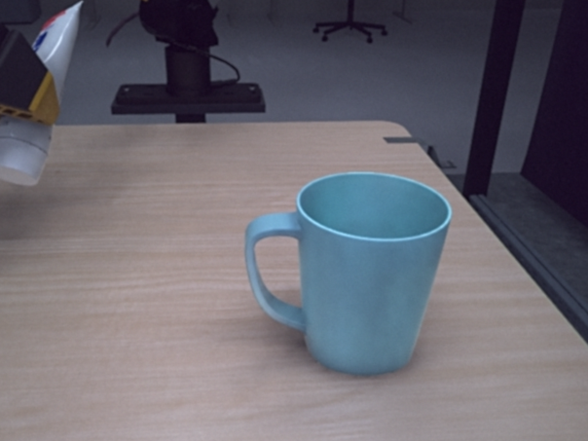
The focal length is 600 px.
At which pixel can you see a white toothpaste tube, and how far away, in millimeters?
(18, 165), 443 millimeters

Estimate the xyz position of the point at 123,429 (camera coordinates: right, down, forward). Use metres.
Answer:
(-0.093, 0.114, 0.319)

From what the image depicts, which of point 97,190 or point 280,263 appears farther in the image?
point 97,190

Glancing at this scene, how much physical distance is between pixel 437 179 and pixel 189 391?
383 mm

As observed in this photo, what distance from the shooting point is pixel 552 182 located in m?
2.12

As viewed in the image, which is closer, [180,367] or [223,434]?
[223,434]

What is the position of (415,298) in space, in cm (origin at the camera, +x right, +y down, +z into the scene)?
(6.8, 4.4, 33.8)

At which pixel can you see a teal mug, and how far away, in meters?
[372,279], 0.322 meters

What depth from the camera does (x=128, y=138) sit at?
2.339 ft

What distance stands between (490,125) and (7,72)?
1.98 metres

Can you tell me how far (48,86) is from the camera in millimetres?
437

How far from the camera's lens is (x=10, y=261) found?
18.28 inches

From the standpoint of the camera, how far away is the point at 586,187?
6.343ft

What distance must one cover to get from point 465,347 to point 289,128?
433 mm

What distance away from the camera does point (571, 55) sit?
77.25 inches

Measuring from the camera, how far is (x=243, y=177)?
2.039 ft

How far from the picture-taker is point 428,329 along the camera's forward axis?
0.41 m

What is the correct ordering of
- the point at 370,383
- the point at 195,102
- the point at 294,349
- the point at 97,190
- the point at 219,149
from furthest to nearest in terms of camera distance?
the point at 195,102
the point at 219,149
the point at 97,190
the point at 294,349
the point at 370,383

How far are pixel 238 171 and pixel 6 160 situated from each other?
0.819 feet
